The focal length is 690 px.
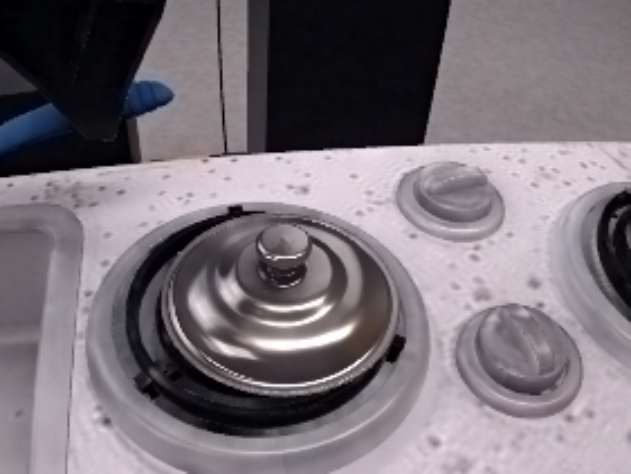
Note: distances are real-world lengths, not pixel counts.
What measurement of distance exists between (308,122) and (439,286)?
0.301 metres

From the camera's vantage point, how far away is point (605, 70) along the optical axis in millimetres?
1770

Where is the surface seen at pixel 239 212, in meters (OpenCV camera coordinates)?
(-0.032, -0.010, 0.287)

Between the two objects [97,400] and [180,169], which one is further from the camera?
[180,169]

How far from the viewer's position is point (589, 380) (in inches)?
10.16

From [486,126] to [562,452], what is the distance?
4.379ft

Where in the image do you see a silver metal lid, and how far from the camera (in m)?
[223,288], 0.238 m

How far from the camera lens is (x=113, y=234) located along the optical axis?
0.299 meters

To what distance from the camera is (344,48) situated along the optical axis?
1.701 feet

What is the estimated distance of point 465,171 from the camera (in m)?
0.317

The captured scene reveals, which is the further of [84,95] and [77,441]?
[84,95]

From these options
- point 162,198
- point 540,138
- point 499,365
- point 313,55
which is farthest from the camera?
point 540,138

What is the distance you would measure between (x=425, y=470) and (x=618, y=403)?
0.088 m

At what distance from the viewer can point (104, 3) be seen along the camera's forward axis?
0.226 meters

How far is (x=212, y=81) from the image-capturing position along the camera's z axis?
1552mm

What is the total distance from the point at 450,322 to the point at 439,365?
2.3 cm

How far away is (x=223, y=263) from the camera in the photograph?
0.810 feet

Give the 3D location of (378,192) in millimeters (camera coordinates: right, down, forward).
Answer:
(30, -22, 332)
